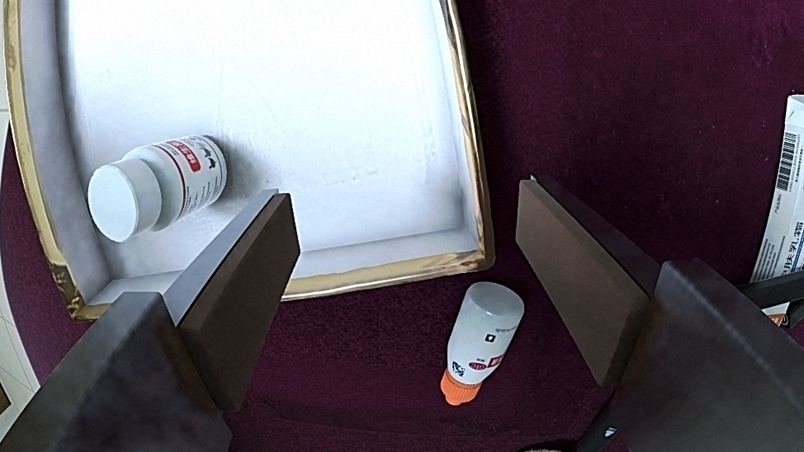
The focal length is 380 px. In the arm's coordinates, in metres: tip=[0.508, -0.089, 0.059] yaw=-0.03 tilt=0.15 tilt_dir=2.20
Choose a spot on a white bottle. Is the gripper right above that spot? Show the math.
White bottle: at (498, 303)
Where the gripper would land: (419, 160)
Error right in the picture ≈ 0.033 m
Error up in the picture ≈ -0.059 m
Picture right, in the arm's axes = (cos(yaw), sin(yaw)) = (cos(-0.03), sin(-0.03)) = (1.000, -0.030)
Picture up, in the arm's axes = (-sin(yaw), cos(yaw)) = (0.030, 1.000)
Move = error right · picture right + error up · picture up = 0.033 · (1.000, -0.030) + (-0.059) · (0.030, 1.000) = (0.031, -0.060) m
Goal = tip + move = (0.508, -0.089) + (0.031, -0.060) = (0.539, -0.149) m
Distance to move = √(0.031² + (-0.060)²) = 0.068 m
Lined up (within 0.02 m)? 0.068 ≥ 0.02, so no
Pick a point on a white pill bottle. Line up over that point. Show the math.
White pill bottle: at (197, 174)
Where the gripper would land: (419, 160)
Error right in the picture ≈ -0.092 m
Error up in the picture ≈ 0.005 m (measured parallel to the ground, though from here the point appears below the landing spot)
Picture right, in the arm's axes = (cos(yaw), sin(yaw)) = (cos(-0.03), sin(-0.03)) = (1.000, -0.030)
Picture up, in the arm's axes = (-sin(yaw), cos(yaw)) = (0.030, 1.000)
Move = error right · picture right + error up · picture up = -0.092 · (1.000, -0.030) + 0.005 · (0.030, 1.000) = (-0.092, 0.008) m
Goal = tip + move = (0.508, -0.089) + (-0.092, 0.008) = (0.416, -0.081) m
Distance to move = √((-0.092)² + 0.008²) = 0.092 m
Lined up to begin with (within 0.02 m)? 0.092 ≥ 0.02, so no
